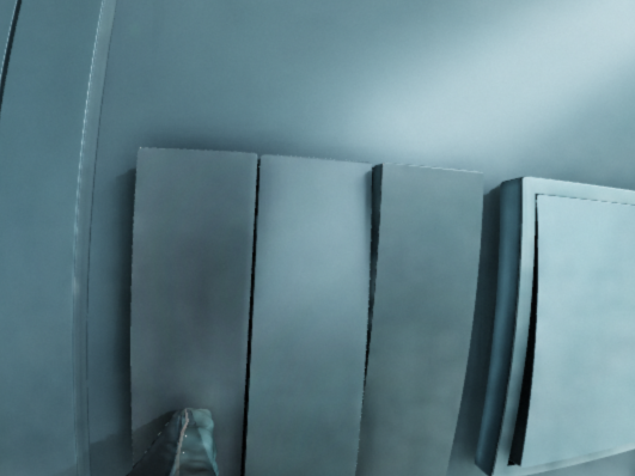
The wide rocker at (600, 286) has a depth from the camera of 121 millimeters.
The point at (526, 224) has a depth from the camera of 119 millimeters.
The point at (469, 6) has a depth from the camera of 130 millimeters.
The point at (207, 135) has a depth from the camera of 116 millimeters.
